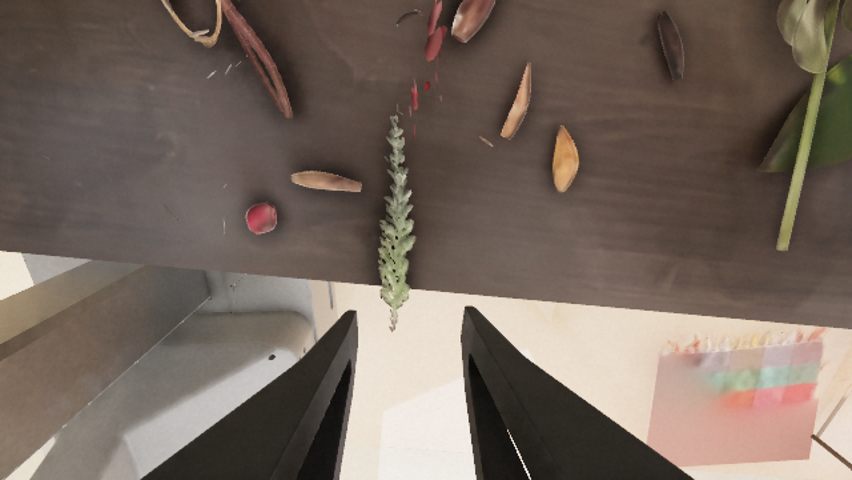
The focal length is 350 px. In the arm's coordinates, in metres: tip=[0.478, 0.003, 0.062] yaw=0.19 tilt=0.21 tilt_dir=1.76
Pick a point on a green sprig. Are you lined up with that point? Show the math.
Green sprig: pixel (404, 266)
Where the gripper would land: (409, 261)
Offset right in the picture ≈ -0.002 m
Offset up in the picture ≈ -0.001 m
Picture right, in the arm's axes = (cos(yaw), sin(yaw)) = (cos(0.19), sin(0.19)) = (0.982, 0.189)
Picture up, in the arm's axes = (-sin(yaw), cos(yaw)) = (-0.189, 0.982)
Move = offset right × picture right + offset up × picture up = -0.002 × (0.982, 0.189) + (-0.001) × (-0.189, 0.982) = (-0.002, -0.001) m
Goal = tip + move = (0.478, 0.003) + (-0.002, -0.001) = (0.476, 0.002) m
Distance to move = √((-0.002)² + (-0.001)²) = 0.002 m
Lined up (within 0.02 m)? 0.002 < 0.02, so yes
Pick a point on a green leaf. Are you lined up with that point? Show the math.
Green leaf: pixel (814, 107)
Where the gripper would land: (409, 261)
Offset right in the picture ≈ 0.152 m
Offset up in the picture ≈ 0.074 m
Picture right, in the arm's axes = (cos(yaw), sin(yaw)) = (cos(0.19), sin(0.19)) = (0.982, 0.189)
Picture up, in the arm's axes = (-sin(yaw), cos(yaw)) = (-0.189, 0.982)
Move = offset right × picture right + offset up × picture up = 0.152 × (0.982, 0.189) + 0.074 × (-0.189, 0.982) = (0.135, 0.101) m
Goal = tip + move = (0.478, 0.003) + (0.135, 0.101) = (0.613, 0.104) m
Distance to move = √(0.135² + 0.101²) = 0.169 m
Lined up (within 0.02 m)? 0.169 ≥ 0.02, so no
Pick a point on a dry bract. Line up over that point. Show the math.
Dry bract: pixel (308, 179)
Where the gripper would land: (409, 261)
Offset right in the picture ≈ -0.043 m
Offset up in the picture ≈ 0.038 m
Picture right, in the arm's axes = (cos(yaw), sin(yaw)) = (cos(0.19), sin(0.19)) = (0.982, 0.189)
Picture up, in the arm's axes = (-sin(yaw), cos(yaw)) = (-0.189, 0.982)
Move = offset right × picture right + offset up × picture up = -0.043 × (0.982, 0.189) + 0.038 × (-0.189, 0.982) = (-0.049, 0.029) m
Goal = tip + move = (0.478, 0.003) + (-0.049, 0.029) = (0.429, 0.032) m
Distance to move = √((-0.049)² + 0.029²) = 0.057 m
Lined up before moving (within 0.02 m)? 0.057 ≥ 0.02, so no
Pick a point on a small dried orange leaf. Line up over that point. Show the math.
Small dried orange leaf: pixel (569, 164)
Where the gripper would land: (409, 261)
Offset right in the picture ≈ 0.067 m
Offset up in the picture ≈ 0.047 m
Picture right, in the arm's axes = (cos(yaw), sin(yaw)) = (cos(0.19), sin(0.19)) = (0.982, 0.189)
Picture up, in the arm's axes = (-sin(yaw), cos(yaw)) = (-0.189, 0.982)
Move = offset right × picture right + offset up × picture up = 0.067 × (0.982, 0.189) + 0.047 × (-0.189, 0.982) = (0.057, 0.059) m
Goal = tip + move = (0.478, 0.003) + (0.057, 0.059) = (0.535, 0.062) m
Distance to move = √(0.057² + 0.059²) = 0.082 m
Lined up before moving (within 0.02 m)? 0.082 ≥ 0.02, so no
